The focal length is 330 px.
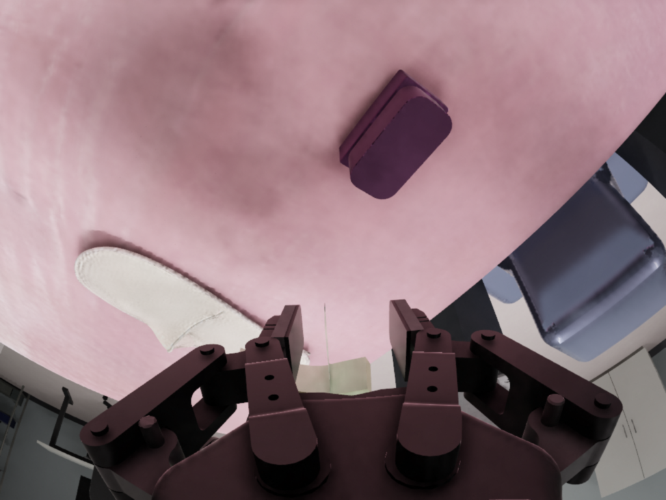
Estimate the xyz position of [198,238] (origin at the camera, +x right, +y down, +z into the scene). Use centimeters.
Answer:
(-10.6, -0.9, 24.7)

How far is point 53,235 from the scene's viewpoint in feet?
0.79

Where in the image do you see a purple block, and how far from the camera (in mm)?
[374,152], 158 mm

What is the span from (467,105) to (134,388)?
0.62 metres

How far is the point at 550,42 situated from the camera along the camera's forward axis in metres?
0.14

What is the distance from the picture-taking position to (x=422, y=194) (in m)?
0.22

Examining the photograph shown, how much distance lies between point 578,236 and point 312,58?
398mm

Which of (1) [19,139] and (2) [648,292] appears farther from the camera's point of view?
(2) [648,292]

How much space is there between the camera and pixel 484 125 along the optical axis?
0.18 metres

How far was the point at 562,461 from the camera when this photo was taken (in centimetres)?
5.0

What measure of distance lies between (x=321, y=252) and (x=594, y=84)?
0.24 meters

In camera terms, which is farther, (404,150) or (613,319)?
(613,319)

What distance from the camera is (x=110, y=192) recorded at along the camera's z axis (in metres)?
0.21

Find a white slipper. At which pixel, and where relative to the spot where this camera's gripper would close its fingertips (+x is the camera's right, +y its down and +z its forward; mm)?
[154,295], offset (-169, 7, 123)

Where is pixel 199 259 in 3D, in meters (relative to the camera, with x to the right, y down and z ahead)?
(-0.112, 0.008, 0.262)

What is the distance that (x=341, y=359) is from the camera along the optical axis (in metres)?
0.37

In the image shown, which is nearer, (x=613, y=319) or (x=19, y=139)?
(x=19, y=139)

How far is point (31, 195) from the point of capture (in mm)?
209

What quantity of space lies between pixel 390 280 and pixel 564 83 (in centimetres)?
20.7
